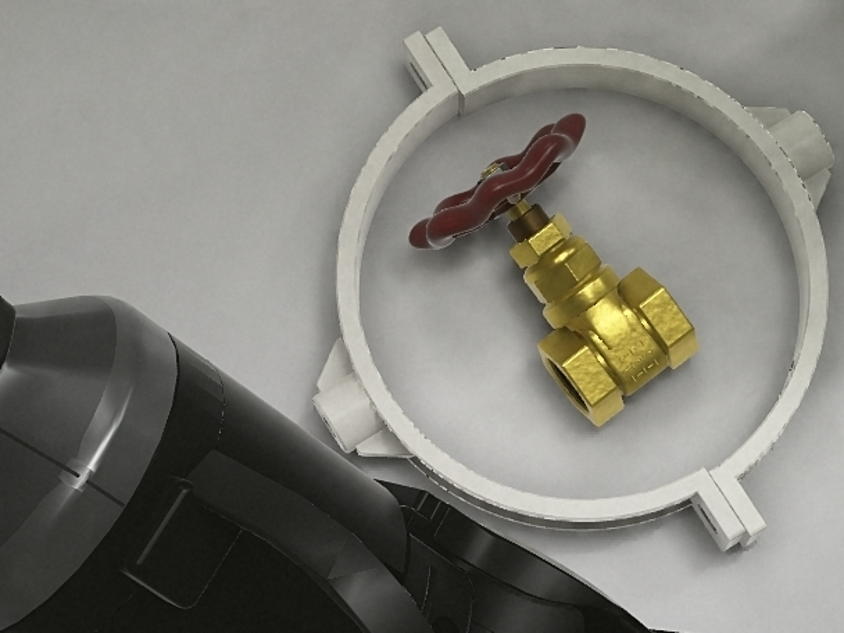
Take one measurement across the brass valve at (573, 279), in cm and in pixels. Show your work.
Physical span ≈ 6.5 cm
Edge pixels: (487, 167), (651, 380)
Span in pixels = sqrt((651 - 487)^2 + (380 - 167)^2) = 269 px
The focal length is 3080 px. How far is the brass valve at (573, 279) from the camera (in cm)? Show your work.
Distance = focal length * physical span / span in pixels = 3080 * 6.5 / 269 = 74.4 cm
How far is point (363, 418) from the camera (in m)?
0.744
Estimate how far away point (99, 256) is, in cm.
76.7
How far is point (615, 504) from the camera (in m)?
0.738
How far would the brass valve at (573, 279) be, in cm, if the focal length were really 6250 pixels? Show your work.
Distance = focal length * physical span / span in pixels = 6250 * 6.5 / 269 = 151.0 cm
